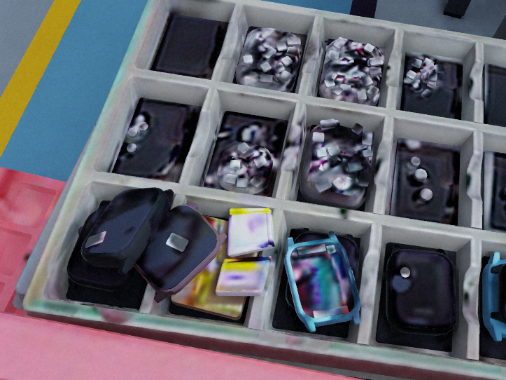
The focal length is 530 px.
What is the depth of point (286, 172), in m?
0.32
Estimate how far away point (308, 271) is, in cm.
29.3
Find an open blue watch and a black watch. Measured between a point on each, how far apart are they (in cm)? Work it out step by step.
Open blue watch: pixel (334, 303), depth: about 28.6 cm
Black watch: pixel (425, 285), depth: about 30.1 cm
Gap across the image: about 5.3 cm
Depth gap = 30.1 - 28.6 = 1.5 cm
Straight-line distance = sqrt(gap across the image^2 + depth gap^2) = sqrt(5.3^2 + 1.5^2) = 5.5 cm
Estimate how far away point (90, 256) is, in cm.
27.5
